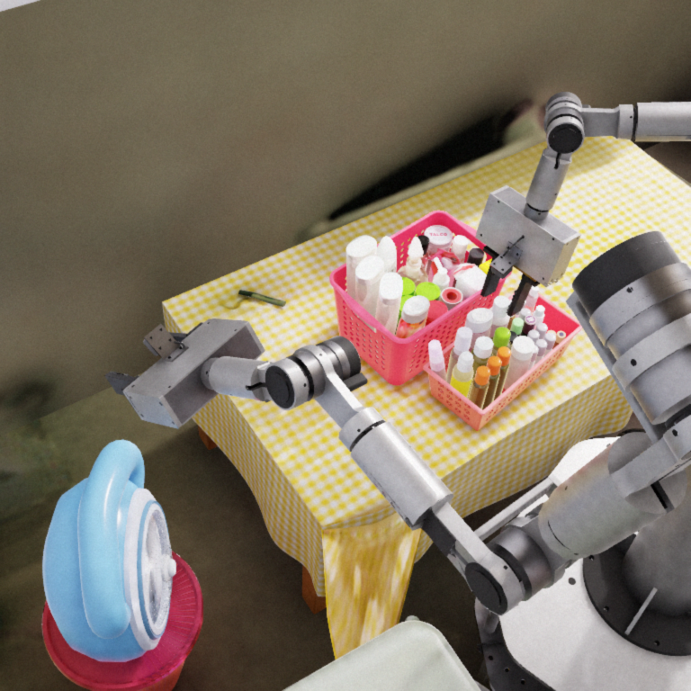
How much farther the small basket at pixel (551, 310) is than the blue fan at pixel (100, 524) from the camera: 0.4 m.
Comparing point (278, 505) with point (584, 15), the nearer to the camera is point (278, 505).
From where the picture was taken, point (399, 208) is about 1.9 m away.
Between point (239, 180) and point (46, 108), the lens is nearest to point (46, 108).
